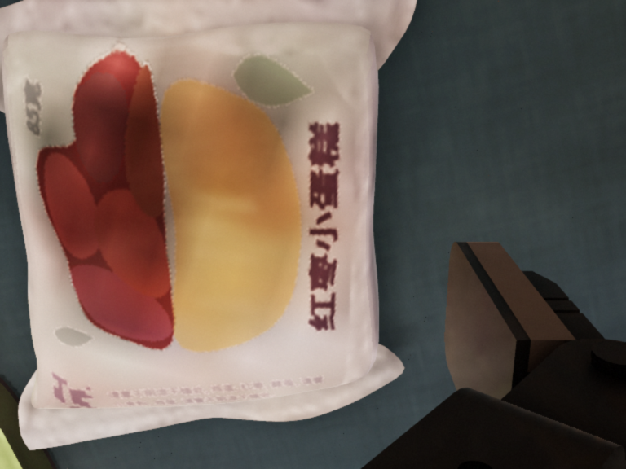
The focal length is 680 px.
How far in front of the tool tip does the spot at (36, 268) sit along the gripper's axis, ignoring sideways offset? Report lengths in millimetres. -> About 31 millimetres
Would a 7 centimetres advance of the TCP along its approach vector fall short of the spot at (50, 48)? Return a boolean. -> False
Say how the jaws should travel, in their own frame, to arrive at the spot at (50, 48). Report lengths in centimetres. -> 3.4 centimetres left, then 3.8 centimetres up, then 3.5 centimetres forward
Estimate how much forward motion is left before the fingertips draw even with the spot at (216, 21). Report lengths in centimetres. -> About 3.9 centimetres
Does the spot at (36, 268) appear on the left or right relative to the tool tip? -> Left
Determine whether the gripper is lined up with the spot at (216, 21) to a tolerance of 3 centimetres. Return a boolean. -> False
